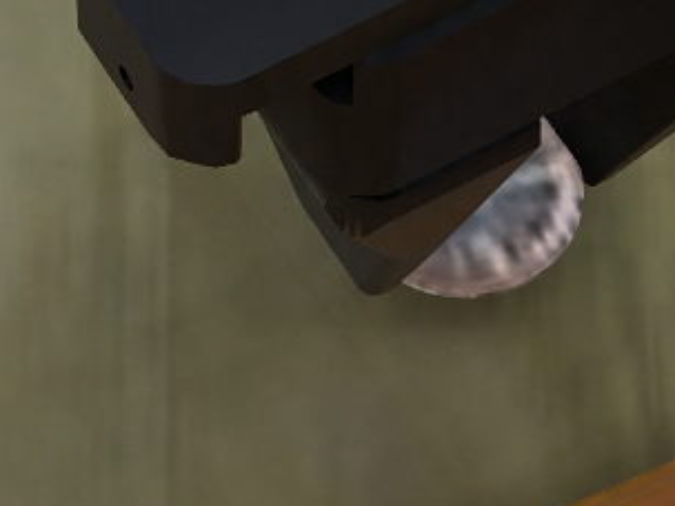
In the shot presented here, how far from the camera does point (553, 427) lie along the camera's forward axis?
20.41 inches

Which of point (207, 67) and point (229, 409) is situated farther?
point (229, 409)

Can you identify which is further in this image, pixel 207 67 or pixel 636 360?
pixel 636 360

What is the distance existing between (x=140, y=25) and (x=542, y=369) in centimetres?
13.7

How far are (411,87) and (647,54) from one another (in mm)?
29

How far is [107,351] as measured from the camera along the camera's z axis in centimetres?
52.2

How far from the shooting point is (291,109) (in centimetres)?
41.6

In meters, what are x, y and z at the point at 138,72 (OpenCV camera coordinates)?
(-0.017, -0.015, 0.398)

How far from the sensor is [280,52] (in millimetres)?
394

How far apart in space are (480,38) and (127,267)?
0.127 m

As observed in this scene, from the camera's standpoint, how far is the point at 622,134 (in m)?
0.490

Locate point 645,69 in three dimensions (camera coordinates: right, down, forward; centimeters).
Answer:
(3.1, -1.8, 47.8)

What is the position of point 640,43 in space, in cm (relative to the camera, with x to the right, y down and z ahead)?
(2.7, -1.9, 42.4)

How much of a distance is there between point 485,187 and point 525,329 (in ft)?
0.285

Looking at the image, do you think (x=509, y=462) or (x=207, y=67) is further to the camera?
(x=509, y=462)

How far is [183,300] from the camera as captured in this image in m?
0.526

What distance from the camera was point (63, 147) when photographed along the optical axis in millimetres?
536

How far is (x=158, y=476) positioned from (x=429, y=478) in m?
0.029

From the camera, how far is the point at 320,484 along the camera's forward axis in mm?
514

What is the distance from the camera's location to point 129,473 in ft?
1.688

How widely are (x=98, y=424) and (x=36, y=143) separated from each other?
0.037 m
